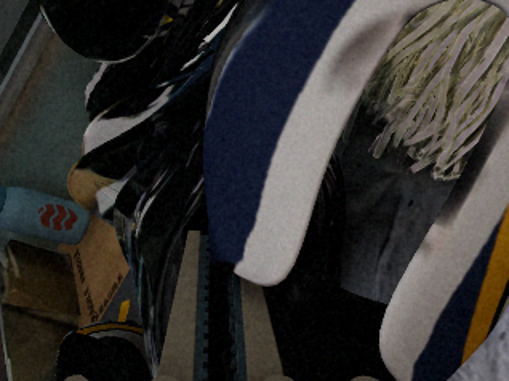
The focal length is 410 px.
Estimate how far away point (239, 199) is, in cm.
12.0
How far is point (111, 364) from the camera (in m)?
0.446
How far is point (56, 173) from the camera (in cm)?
68.6
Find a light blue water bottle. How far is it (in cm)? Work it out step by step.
Pixel: (68, 218)
Opposite edges: (3, 205), (87, 229)
Size in the image = √((87 - 3)² + (229 - 205)²) = 87 px
True size ≈ 13.1 cm
Distance = focal length × true size / size in the image = 410 × 13.1 / 87 = 61.7 cm
